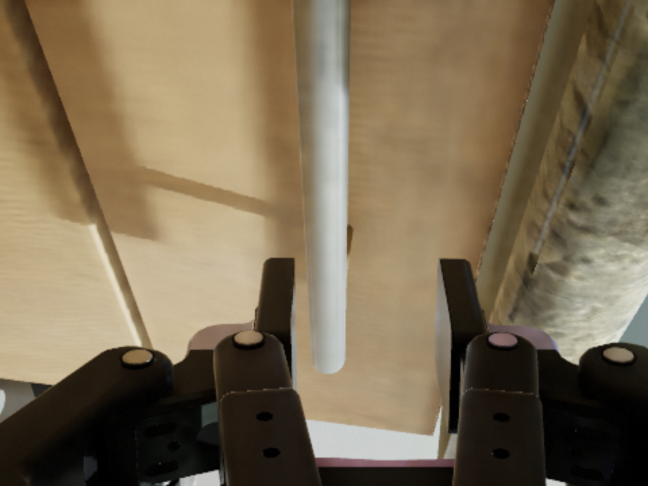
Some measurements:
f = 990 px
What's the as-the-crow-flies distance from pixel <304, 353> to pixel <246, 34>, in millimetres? 176 mm
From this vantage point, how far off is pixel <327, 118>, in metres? 0.20 m
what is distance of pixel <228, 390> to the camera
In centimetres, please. 15 cm
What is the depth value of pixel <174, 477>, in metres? 0.17 m
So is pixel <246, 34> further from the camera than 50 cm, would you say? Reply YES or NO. NO
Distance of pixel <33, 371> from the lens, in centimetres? 44 cm
